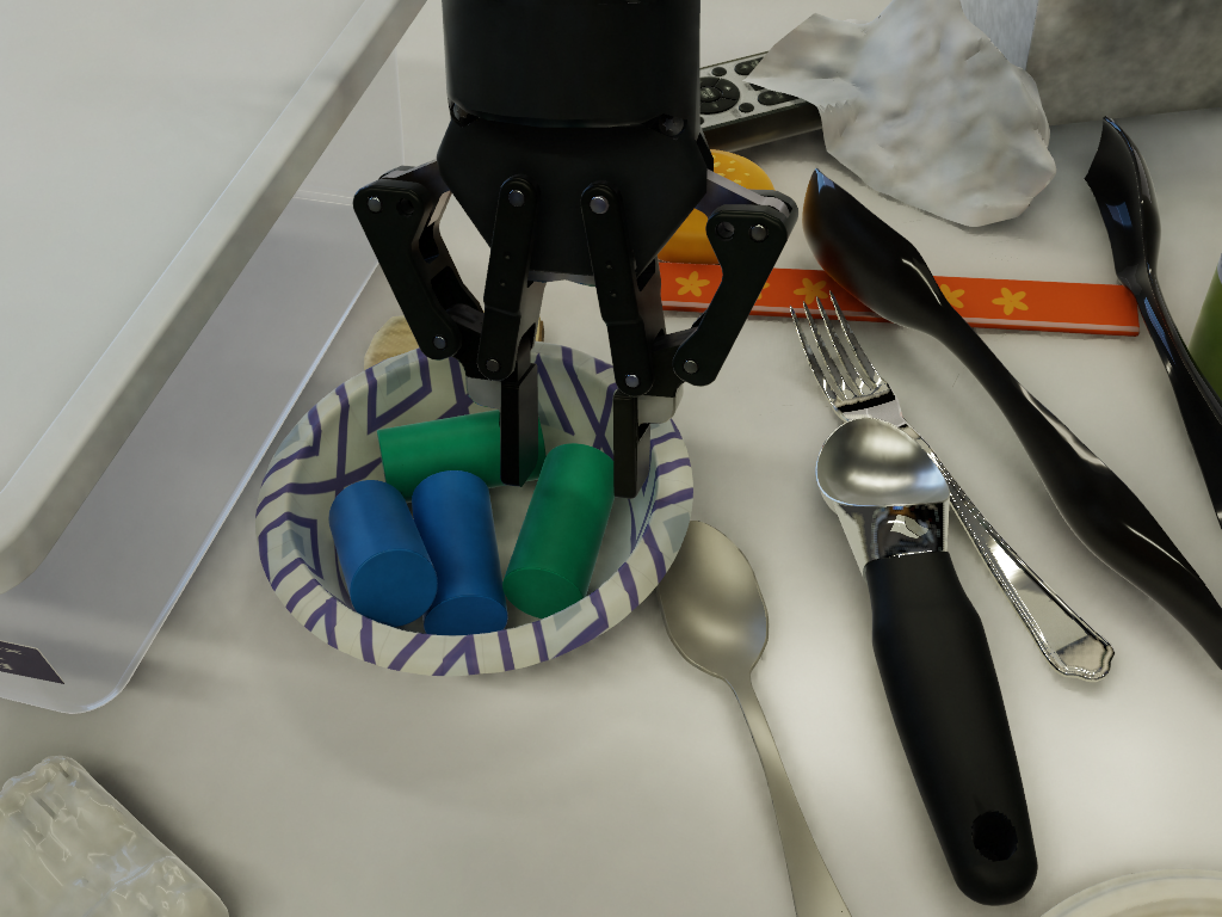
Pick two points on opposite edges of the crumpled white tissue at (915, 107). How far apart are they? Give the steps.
True span ≈ 8.2 cm
Opposite edges: (858, 176), (980, 30)
Span in pixels = sqrt((980 - 858)^2 + (176 - 30)^2) = 190 px
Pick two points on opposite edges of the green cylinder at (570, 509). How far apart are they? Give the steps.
True span ≈ 6.4 cm
Opposite edges: (535, 617), (591, 446)
Span in pixels = sqrt((591 - 535)^2 + (617 - 446)^2) = 180 px
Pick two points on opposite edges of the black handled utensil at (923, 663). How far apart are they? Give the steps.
True span ≈ 3.6 cm
Opposite edges: (880, 678), (987, 643)
Span in pixels = sqrt((987 - 880)^2 + (678 - 643)^2) = 113 px
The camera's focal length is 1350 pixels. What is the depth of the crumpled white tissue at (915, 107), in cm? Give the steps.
Distance from the camera = focal length * true span / span in pixels = 1350 * 8.2 / 190 = 58.3 cm
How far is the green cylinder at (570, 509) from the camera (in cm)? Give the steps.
Distance from the camera = focal length * true span / span in pixels = 1350 * 6.4 / 180 = 48.0 cm
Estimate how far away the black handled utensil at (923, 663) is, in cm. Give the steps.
Distance from the camera = focal length * true span / span in pixels = 1350 * 3.6 / 113 = 43.0 cm
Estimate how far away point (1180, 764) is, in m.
0.425
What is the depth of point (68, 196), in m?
0.459
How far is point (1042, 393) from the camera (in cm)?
53.4
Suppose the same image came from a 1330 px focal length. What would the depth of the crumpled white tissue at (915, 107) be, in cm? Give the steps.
Distance from the camera = focal length * true span / span in pixels = 1330 * 8.2 / 190 = 57.4 cm
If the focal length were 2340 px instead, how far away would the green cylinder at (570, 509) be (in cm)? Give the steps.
Distance from the camera = focal length * true span / span in pixels = 2340 * 6.4 / 180 = 83.2 cm
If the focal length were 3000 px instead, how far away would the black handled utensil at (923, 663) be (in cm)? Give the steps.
Distance from the camera = focal length * true span / span in pixels = 3000 * 3.6 / 113 = 95.6 cm
